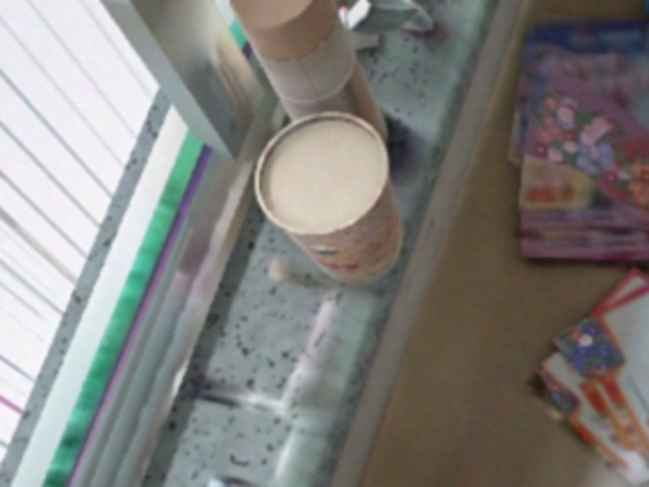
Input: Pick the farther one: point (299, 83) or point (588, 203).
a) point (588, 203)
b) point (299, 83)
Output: a) point (588, 203)
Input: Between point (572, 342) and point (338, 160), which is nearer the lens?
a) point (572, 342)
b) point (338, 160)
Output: b) point (338, 160)
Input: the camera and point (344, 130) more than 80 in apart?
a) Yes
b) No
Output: b) No
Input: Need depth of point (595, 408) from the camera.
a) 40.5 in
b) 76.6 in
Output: a) 40.5 in
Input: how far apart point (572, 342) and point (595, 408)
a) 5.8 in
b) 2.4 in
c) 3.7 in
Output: b) 2.4 in
